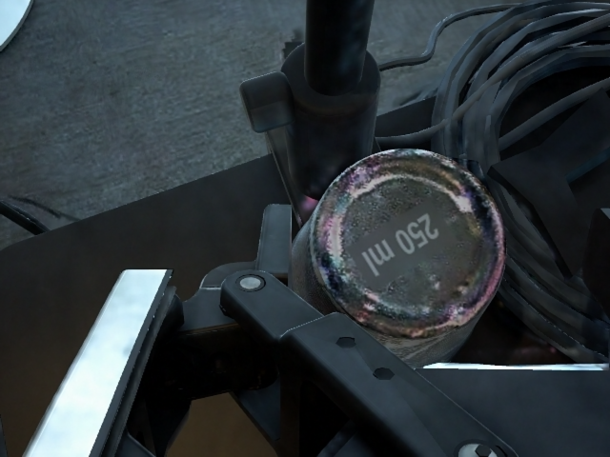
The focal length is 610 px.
Prompt: Of the spot at 152,55 and the spot at 446,98, which has the smaller depth?
1) the spot at 152,55 2) the spot at 446,98
Response: 2

Prompt: The spot at 152,55 and the spot at 226,108: distance?
1) 124 mm 2) 200 mm
Response: 2

Prompt: Let me know the depth of the cord at 559,42.
1) 103 mm 2) 165 mm 3) 265 mm
Response: 3

Prompt: From where this photo was taken, how far away is the spot at 226,108?
1) 1162 mm 2) 741 mm
Response: 1

Prompt: How far back from the lens is the spot at 442,87?
1) 268 mm 2) 514 mm
Response: 1

Prompt: Is the camera closer to the spot at 8,189 than to the spot at 47,297?
1) No 2) Yes
Response: 1

Prompt: For this image, determine the depth of the spot at 524,327.
1) 428 mm 2) 237 mm
Response: 2

